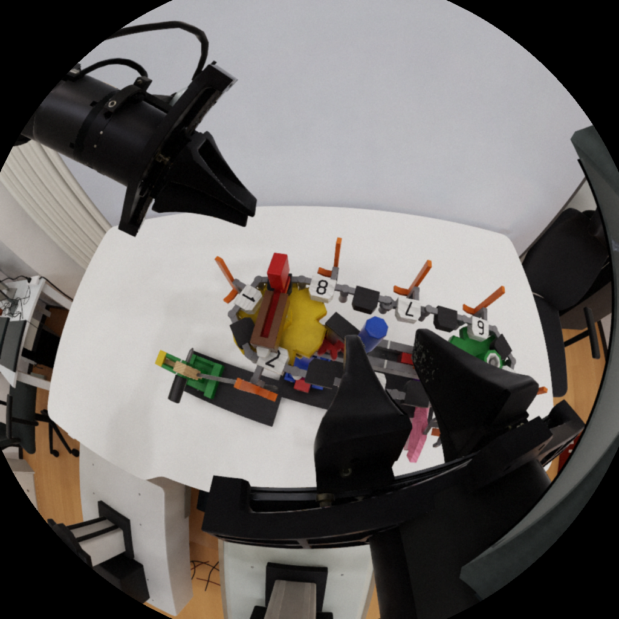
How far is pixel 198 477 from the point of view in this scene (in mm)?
265

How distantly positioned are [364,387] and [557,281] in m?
1.143

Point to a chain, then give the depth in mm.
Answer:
(450, 317), 188 mm

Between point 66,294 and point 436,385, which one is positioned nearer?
point 436,385

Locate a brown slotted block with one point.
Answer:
(262,342)

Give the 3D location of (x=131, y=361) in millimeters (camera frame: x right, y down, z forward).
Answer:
(-337, 98, 345)

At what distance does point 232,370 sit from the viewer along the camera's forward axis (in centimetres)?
33.1

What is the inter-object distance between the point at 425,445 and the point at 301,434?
18.9 cm

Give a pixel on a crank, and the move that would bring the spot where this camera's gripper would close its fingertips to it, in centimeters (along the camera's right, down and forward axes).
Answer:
(373, 334), offset (-0.5, -0.5, 0.9)

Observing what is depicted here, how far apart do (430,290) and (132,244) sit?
70.6 cm

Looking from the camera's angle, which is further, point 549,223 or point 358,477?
point 549,223

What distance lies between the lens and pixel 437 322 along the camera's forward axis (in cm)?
18.8

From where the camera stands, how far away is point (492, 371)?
68 millimetres

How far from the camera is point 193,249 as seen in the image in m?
0.446

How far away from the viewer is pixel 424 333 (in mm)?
108

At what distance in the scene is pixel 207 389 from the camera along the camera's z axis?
12.14 inches

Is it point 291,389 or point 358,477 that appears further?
point 291,389

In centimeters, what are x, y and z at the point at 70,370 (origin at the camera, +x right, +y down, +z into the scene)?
(-56.8, 14.6, 33.0)

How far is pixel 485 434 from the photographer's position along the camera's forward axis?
0.184 feet

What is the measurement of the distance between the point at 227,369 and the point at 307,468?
0.618ft
